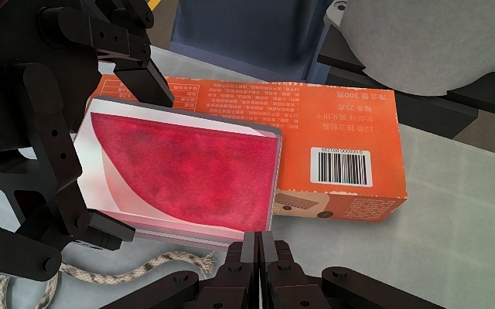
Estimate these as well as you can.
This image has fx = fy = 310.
I need to move sideways to line up with the beige rope at (120, 278), and the move is ten centimetres left.
In the comparison of pixel (331, 126) and pixel (309, 207), the gripper's nearest is pixel (309, 207).
Getting the TCP in line with pixel (489, 297) takes sixteen centimetres right and six centimetres down.
Looking down the gripper's axis, the fingertips are behind the beige rope at (120, 278) by six centimetres.
Pixel (489, 297) is at a depth of twenty-one centimetres.
